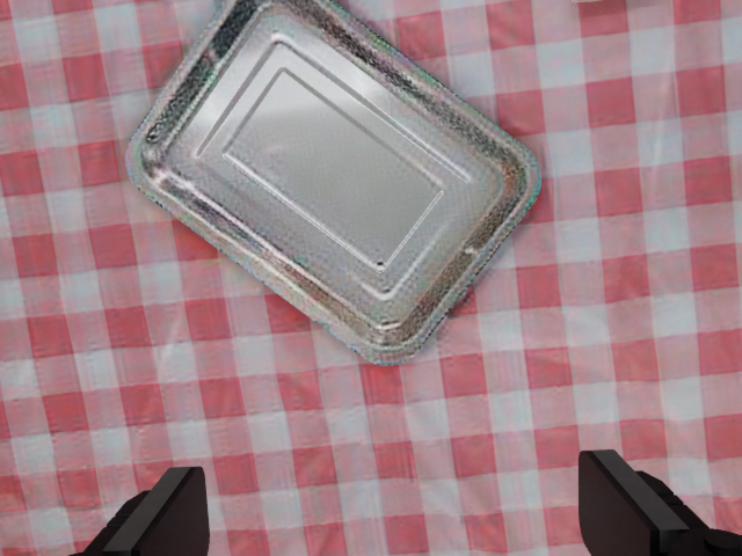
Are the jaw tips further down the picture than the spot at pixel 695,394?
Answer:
Yes
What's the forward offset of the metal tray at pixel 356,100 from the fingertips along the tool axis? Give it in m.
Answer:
Roughly 0.308 m
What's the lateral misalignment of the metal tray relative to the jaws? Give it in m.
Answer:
0.020 m left
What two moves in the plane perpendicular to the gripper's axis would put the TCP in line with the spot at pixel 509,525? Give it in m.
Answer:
0.096 m right; 0.175 m down
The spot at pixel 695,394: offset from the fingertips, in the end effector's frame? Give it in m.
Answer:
0.227 m right; 0.070 m down; 0.299 m forward
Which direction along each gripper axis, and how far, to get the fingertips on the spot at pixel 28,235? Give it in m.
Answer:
0.268 m left; 0.044 m up; 0.320 m forward
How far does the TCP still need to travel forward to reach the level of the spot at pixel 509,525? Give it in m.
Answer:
Roughly 0.303 m
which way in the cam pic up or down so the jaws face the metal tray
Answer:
Up
